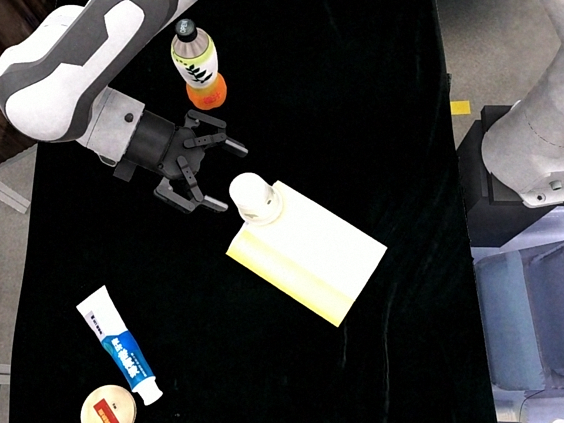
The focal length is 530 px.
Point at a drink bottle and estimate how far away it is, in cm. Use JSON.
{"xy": [202, 59], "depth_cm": 79.7}
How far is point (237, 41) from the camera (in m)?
0.98
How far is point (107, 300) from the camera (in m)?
0.82
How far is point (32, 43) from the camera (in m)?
0.58
